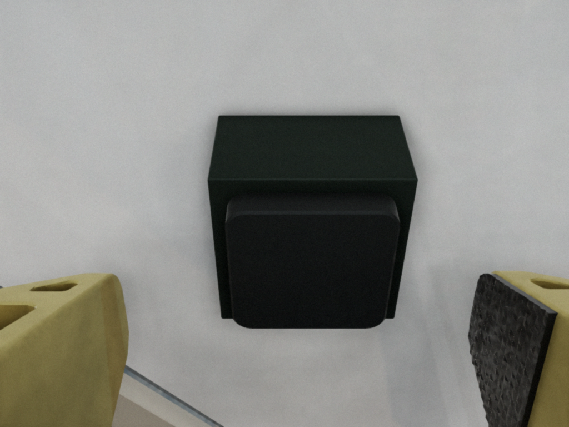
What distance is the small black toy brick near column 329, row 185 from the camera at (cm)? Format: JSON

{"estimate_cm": 9.2}

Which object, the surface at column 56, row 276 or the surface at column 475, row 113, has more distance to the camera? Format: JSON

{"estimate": "surface at column 56, row 276"}

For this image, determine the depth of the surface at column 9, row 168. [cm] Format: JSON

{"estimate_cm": 11.4}

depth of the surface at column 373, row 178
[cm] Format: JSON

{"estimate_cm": 9.1}

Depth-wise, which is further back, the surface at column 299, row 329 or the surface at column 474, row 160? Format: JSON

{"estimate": "surface at column 299, row 329"}

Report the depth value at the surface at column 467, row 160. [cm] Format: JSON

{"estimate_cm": 11.3}

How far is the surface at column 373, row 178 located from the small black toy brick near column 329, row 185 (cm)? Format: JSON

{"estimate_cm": 0.7}

